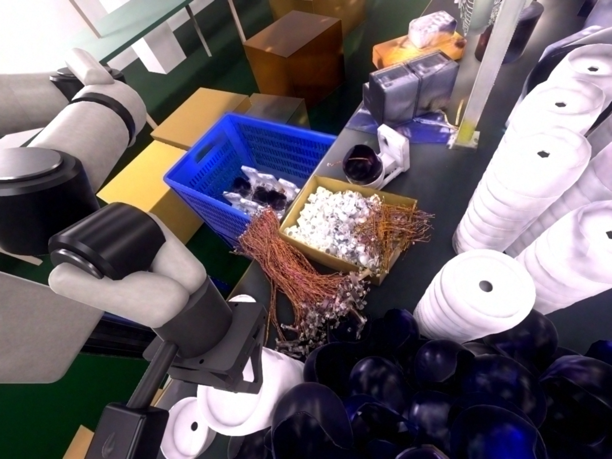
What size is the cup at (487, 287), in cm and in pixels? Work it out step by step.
Physical span ≈ 11.2 cm
Edges: (454, 322), (515, 260)
Span in the image = √((515 − 454)² + (322 − 260)²) = 87 px
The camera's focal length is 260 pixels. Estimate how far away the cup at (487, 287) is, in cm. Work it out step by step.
Depth = focal length × physical span / span in the image = 260 × 11.2 / 87 = 33.5 cm
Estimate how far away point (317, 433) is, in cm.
36.2
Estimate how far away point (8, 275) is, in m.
0.448
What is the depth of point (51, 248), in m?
0.173
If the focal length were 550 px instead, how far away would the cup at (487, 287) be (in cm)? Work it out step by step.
Depth = focal length × physical span / span in the image = 550 × 11.2 / 87 = 70.8 cm
